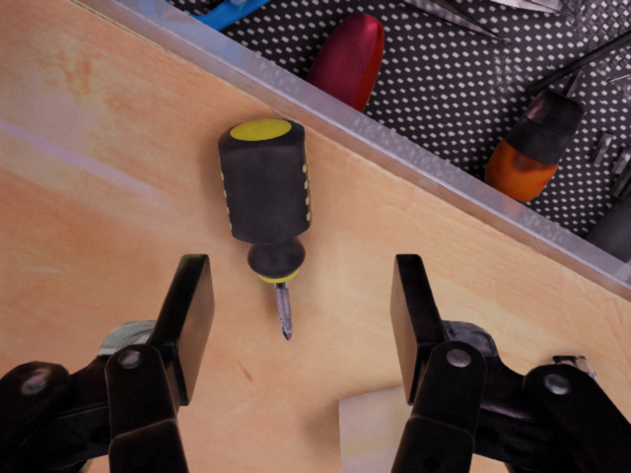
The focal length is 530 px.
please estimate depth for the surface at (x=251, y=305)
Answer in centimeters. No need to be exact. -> Looking through the camera, the surface at (x=251, y=305) is about 25 cm away.
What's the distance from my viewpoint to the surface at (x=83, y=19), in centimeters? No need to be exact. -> From the lens, the surface at (x=83, y=19) is about 18 cm away.
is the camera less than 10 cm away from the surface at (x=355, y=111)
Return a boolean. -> False
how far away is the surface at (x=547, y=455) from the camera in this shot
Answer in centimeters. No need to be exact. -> Along the camera's viewing axis, the surface at (x=547, y=455) is 11 cm out.
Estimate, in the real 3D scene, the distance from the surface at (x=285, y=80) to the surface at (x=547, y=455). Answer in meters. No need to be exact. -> The Euclidean distance from the surface at (x=285, y=80) to the surface at (x=547, y=455) measures 0.18 m.
